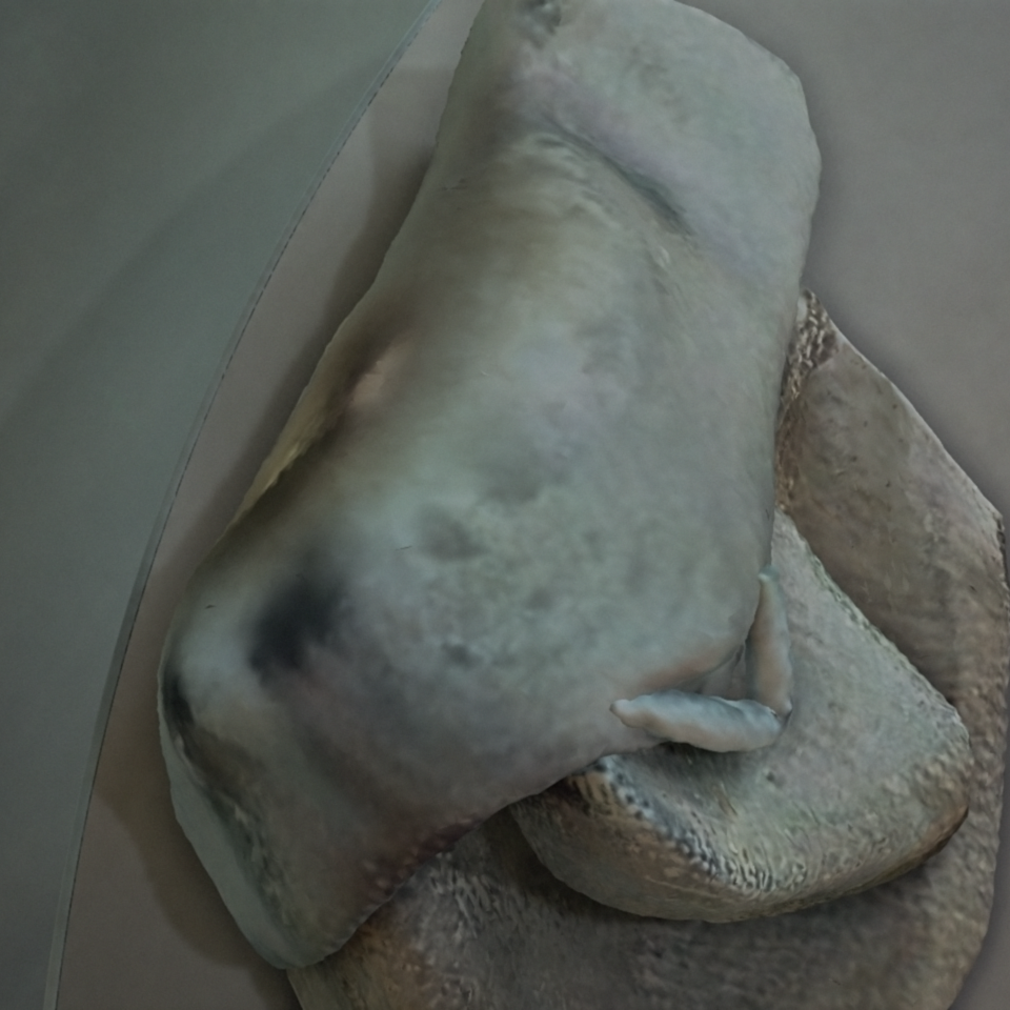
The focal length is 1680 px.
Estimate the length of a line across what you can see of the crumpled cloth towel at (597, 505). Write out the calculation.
Physical span ≈ 14.7 cm
Edges: (240, 505), (991, 505)
Span in the image = 991 - 240 = 751 px
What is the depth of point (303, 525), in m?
0.296
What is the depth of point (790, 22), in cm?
38.7
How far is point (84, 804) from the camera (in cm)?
35.3
